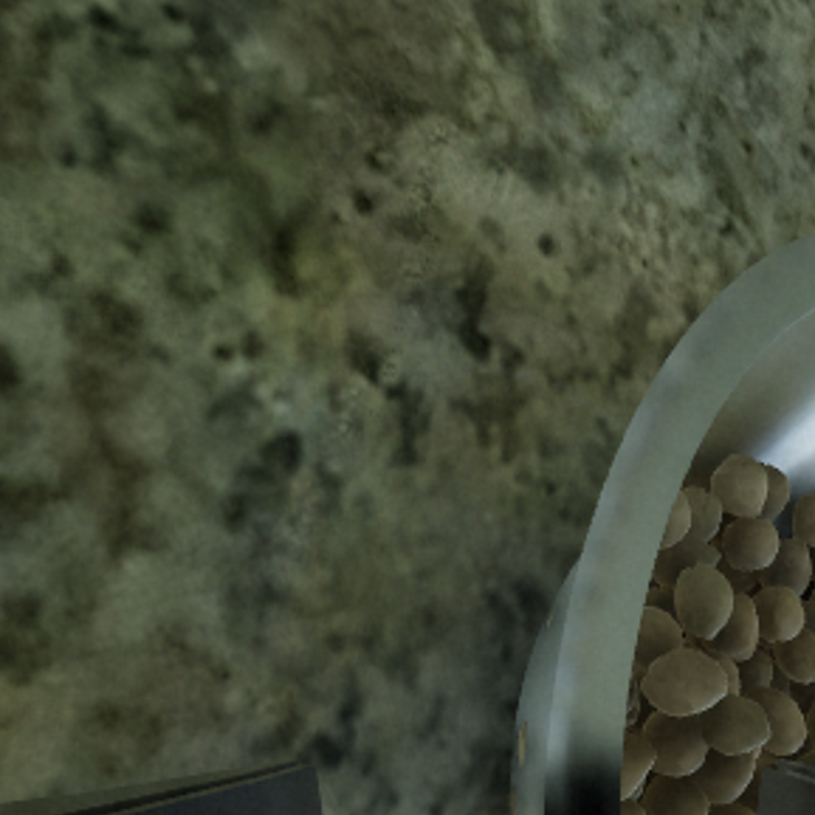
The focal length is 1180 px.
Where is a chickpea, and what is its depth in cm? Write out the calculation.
Position in the image: (734, 492)
Edge pixels: (720, 465), (740, 569)
Span in the image = sqrt((740 - 720)^2 + (569 - 465)^2) = 106 px
Physical span ≈ 1.5 cm
Distance from the camera = focal length * physical span / span in the image = 1180 * 1.5 / 106 = 16.7 cm
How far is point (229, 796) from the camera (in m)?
0.079
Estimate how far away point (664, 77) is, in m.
0.197
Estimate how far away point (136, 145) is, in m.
0.134
